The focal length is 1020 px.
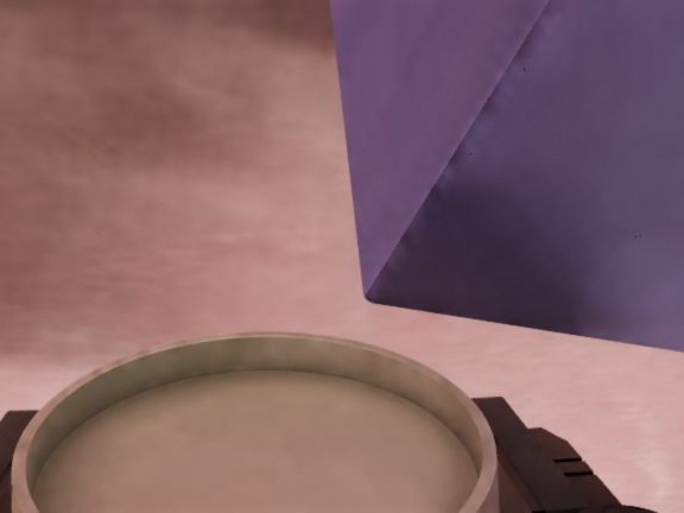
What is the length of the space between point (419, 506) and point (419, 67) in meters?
0.047

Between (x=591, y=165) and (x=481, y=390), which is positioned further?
(x=481, y=390)

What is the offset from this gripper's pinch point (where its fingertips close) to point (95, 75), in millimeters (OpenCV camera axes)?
(-34, -65, 40)

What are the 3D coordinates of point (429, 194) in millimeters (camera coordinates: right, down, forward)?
(9, -6, 106)

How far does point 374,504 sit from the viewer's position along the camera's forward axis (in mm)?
108

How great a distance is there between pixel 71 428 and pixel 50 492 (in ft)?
0.041

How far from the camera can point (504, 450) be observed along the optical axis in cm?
12.8

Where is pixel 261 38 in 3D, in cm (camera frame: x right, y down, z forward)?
(-1.4, -3.9, 18.3)

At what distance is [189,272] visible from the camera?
0.816 feet

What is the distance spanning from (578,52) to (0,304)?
0.203 meters

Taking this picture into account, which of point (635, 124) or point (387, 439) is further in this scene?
point (387, 439)

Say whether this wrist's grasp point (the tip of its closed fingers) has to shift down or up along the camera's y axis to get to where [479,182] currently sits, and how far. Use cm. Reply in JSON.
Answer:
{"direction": "up", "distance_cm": 3.8}

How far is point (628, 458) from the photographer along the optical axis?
1.208 feet

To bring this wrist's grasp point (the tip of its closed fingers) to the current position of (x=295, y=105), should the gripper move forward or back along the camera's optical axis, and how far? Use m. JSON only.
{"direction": "forward", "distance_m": 0.050}

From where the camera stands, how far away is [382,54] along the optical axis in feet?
0.405

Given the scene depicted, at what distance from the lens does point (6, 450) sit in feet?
0.422

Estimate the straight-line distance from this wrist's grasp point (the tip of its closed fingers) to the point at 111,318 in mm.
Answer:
129

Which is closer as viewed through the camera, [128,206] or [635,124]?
[635,124]

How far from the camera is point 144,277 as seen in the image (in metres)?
0.250

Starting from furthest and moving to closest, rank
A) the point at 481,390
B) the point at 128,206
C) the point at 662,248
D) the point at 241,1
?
the point at 481,390, the point at 128,206, the point at 241,1, the point at 662,248

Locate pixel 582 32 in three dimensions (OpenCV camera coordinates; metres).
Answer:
(0.020, -0.019, 0.086)

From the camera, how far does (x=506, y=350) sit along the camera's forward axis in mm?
292

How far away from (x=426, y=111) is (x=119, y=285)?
0.160m

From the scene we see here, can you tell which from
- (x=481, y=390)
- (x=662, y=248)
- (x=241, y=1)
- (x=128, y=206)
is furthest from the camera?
(x=481, y=390)

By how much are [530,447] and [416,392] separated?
1.6 cm

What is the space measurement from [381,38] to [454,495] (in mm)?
54

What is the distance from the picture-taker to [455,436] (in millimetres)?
121
